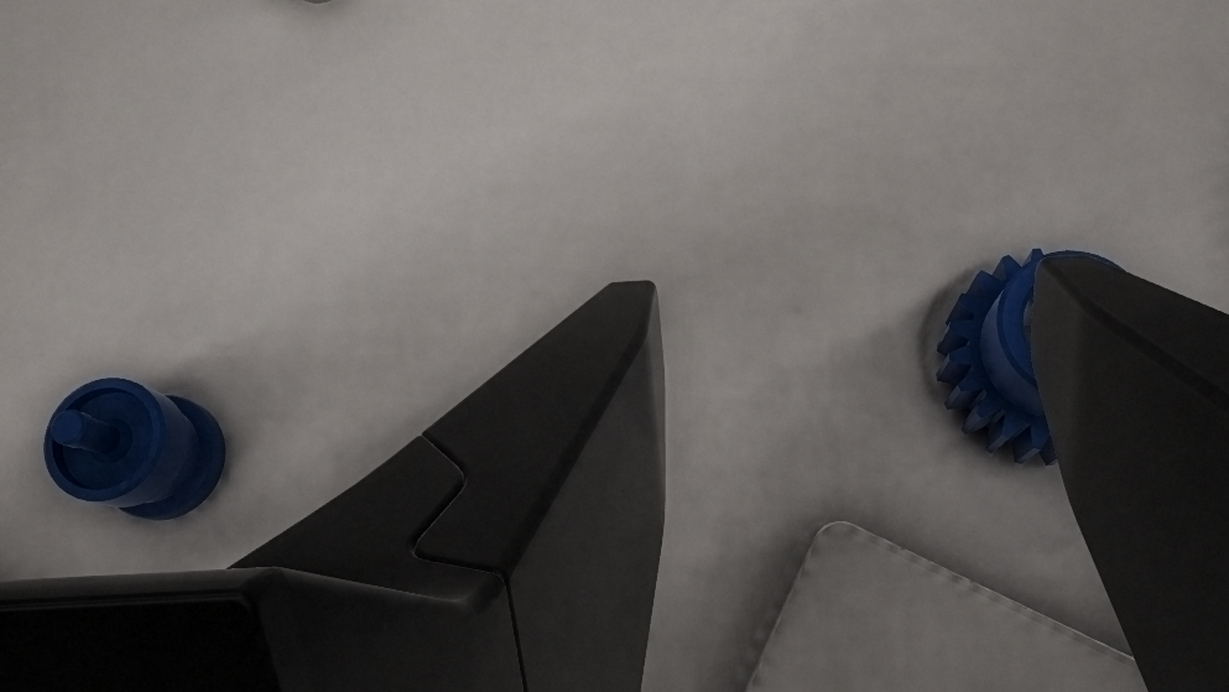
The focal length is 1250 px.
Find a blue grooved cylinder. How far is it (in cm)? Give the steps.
Position in the image: (94, 428)
Opposite edges: (115, 507), (153, 390)
Apparent span = √((153 - 115)² + (507 - 390)²) = 123 px
True span ≈ 1.3 cm
Depth = focal length × true span / apparent span = 1250 × 1.3 / 123 = 13.2 cm
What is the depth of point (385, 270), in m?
0.15
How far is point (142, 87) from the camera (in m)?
0.16
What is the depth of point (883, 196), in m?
0.15
